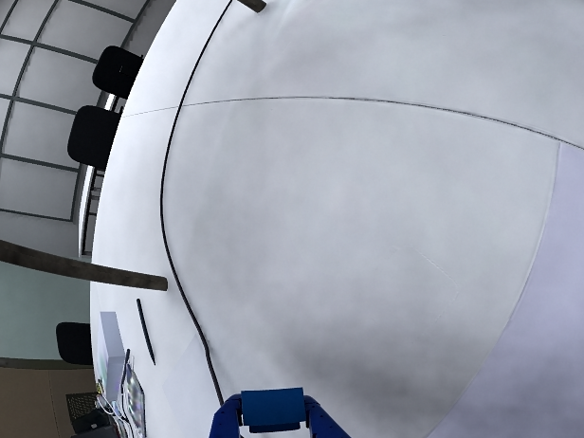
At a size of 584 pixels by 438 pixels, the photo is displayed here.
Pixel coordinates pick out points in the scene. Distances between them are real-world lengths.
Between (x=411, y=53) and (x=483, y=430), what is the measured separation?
0.255 metres

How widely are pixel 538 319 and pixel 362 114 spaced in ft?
0.569

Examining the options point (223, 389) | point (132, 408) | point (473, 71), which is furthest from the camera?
point (132, 408)

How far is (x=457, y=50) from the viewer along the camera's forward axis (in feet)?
0.406

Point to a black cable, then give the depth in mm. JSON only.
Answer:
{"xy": [173, 268], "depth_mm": 327}

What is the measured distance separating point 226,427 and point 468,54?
0.256 m

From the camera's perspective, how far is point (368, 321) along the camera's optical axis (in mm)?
149

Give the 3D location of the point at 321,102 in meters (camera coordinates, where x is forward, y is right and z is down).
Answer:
(0.197, 0.025, -0.096)

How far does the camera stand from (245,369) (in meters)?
0.216

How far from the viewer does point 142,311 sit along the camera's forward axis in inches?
16.59

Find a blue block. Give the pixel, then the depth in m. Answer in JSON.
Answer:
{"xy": [258, 408], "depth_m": 0.103}

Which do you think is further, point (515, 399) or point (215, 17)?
point (215, 17)

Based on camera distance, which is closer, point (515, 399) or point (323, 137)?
point (515, 399)

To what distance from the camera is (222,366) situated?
239 millimetres

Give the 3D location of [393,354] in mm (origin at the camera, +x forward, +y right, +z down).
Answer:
(134, 63, 83)

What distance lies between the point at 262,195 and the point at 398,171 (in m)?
0.123

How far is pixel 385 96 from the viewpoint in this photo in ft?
0.525

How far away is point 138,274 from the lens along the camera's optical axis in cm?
30.2

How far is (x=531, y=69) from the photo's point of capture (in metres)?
0.090
